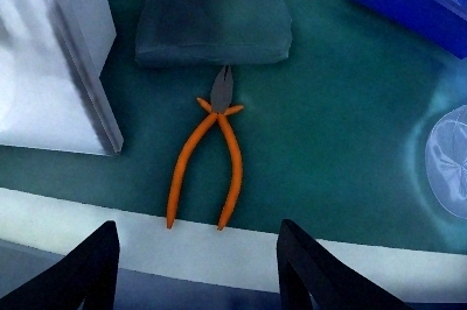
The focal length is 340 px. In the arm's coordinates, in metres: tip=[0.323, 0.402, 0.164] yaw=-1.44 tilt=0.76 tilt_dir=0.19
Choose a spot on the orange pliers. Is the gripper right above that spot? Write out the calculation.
Orange pliers: at (221, 87)
Spot straight below the gripper: (205, 231)
Offset right in the image ~ 0.009 m
Offset up in the image ~ 0.091 m
Image right, in the arm's axes = (cos(yaw), sin(yaw)) = (cos(-1.44), sin(-1.44)) = (0.130, -0.991)
Image up, in the arm's axes = (-sin(yaw), cos(yaw)) = (0.991, 0.130)
Move = offset right * image right + offset up * image up = 0.009 * (0.130, -0.991) + 0.091 * (0.991, 0.130) = (0.091, 0.003) m
New position = tip + move = (0.323, 0.402) + (0.091, 0.003) = (0.414, 0.405) m
Distance to move = sqrt(0.091**2 + 0.003**2) = 0.091 m
Lined up (within 0.02 m)? 0.091 >= 0.02, so no
